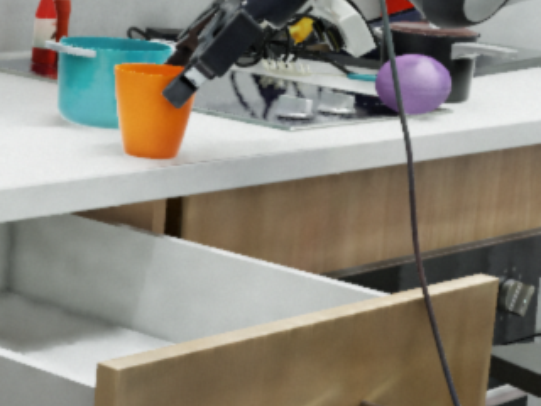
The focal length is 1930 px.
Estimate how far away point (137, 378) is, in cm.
123.9
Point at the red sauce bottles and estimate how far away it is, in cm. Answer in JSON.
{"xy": [41, 56], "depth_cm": 231.9}
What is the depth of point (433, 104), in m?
2.11
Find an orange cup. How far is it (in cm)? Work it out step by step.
Pixel: (164, 131)
Edge pixels: (117, 110), (191, 110)
Size in pixels = 191 - 117 = 74 px
Real size: about 6.7 cm
Depth = focal length * real size / size in pixels = 1930 * 6.7 / 74 = 174.7 cm
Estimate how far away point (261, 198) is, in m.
1.87
